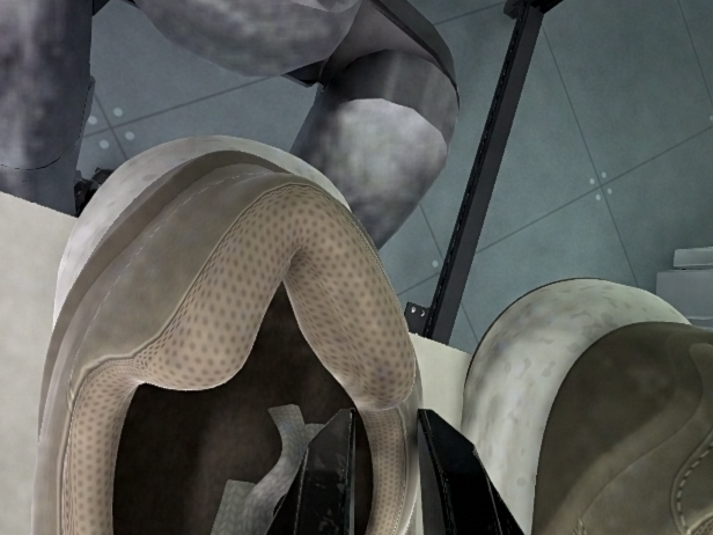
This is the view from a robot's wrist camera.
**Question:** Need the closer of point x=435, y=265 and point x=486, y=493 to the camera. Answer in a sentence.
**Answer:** Comparing point x=435, y=265 with point x=486, y=493, the nearer to the camera is point x=486, y=493.

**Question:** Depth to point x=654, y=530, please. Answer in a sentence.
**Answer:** Point x=654, y=530 appears at a camera distance of 13.0cm.

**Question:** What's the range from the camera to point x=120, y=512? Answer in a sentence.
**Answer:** Measured from the camera, point x=120, y=512 is 11.4cm away.

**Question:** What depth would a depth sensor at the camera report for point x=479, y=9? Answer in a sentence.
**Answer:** The distance between the lens and point x=479, y=9 is 115.0cm.

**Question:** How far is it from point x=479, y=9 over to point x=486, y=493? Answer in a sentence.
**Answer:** Taking depth into account, point x=479, y=9 and point x=486, y=493 are 127.1cm apart.

